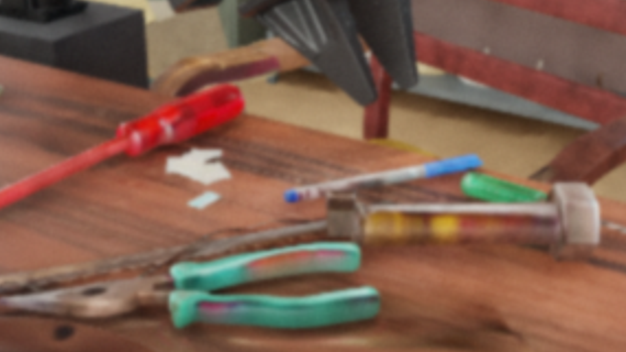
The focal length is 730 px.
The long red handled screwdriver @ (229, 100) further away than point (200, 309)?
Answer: yes
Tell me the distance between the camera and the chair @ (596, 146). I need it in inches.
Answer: ~28.4 inches
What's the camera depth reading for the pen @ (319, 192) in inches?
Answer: ~16.9 inches
